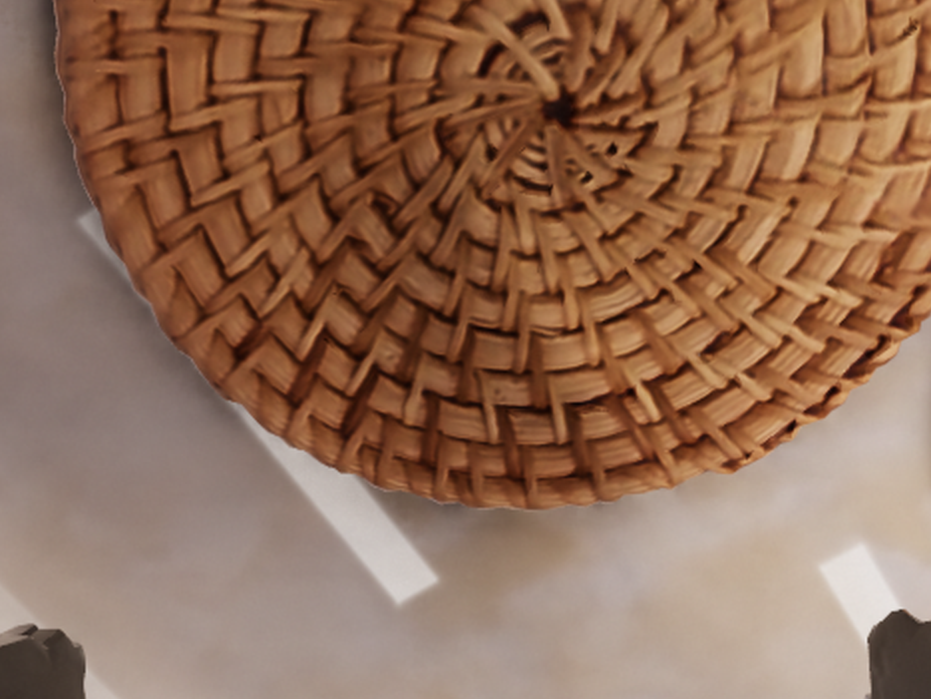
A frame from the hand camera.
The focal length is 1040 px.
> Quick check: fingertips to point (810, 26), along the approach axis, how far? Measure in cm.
4.5
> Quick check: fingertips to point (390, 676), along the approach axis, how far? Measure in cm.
3.3
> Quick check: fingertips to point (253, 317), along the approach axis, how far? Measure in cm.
3.8
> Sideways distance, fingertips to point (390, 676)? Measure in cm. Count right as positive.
-1.0
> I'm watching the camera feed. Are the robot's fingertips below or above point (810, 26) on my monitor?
below
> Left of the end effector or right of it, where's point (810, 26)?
right
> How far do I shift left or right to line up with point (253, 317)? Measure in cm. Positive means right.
-2.6
